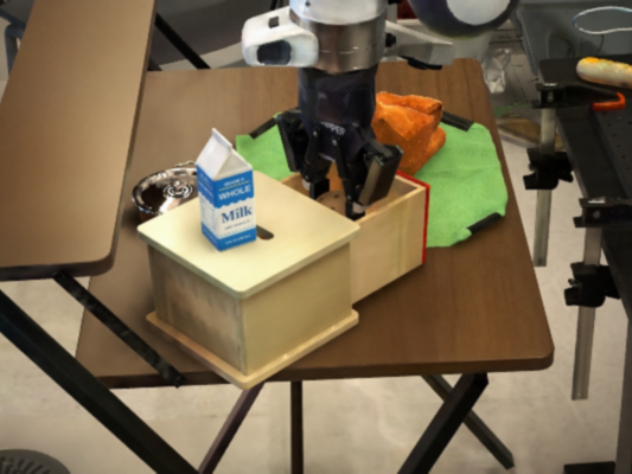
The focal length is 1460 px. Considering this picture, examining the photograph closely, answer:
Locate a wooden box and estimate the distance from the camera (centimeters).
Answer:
[248, 324], 129.7 centimeters

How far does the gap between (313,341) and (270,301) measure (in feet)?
0.26

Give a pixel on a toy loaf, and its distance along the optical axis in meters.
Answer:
(597, 70), 1.784 meters

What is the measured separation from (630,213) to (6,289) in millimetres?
1536

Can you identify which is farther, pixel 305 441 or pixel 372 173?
pixel 305 441

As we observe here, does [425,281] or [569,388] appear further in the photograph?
[569,388]

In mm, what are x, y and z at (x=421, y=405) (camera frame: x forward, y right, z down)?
(2401, 173, 277)

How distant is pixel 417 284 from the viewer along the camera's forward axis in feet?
4.77

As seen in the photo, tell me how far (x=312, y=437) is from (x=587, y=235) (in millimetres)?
949

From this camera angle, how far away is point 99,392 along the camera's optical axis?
4.377ft

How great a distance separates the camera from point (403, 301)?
1431mm

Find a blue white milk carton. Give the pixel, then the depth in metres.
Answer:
[237, 198], 1.294 metres

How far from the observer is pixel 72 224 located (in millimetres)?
1334

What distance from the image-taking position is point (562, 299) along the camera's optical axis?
8.660 ft

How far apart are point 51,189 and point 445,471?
3.502 ft

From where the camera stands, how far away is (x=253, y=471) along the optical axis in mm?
2282

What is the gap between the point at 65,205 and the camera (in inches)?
53.65

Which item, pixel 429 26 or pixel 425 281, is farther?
pixel 425 281

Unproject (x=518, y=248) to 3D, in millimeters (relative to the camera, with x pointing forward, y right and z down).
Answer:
(1502, 208, 12)

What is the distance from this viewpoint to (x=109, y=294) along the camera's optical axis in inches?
57.53
